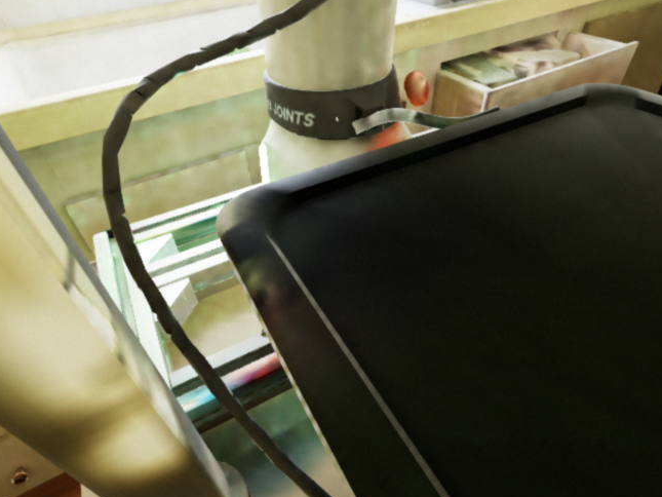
**Question:** Determine whether pixel (536, 56) is located at a distance greater than 300 millimeters from the camera.
**Answer:** yep

**Question:** Determine whether pixel (274, 43) is located at a distance greater than 210 millimeters from the camera.
**Answer:** yep

**Question:** Determine whether pixel (51, 359) is located at a distance greater than 72 millimeters from the camera.
**Answer:** yep

**Question:** Determine whether pixel (429, 234) is located at a distance greater than 300 millimeters from the camera.
**Answer:** nope

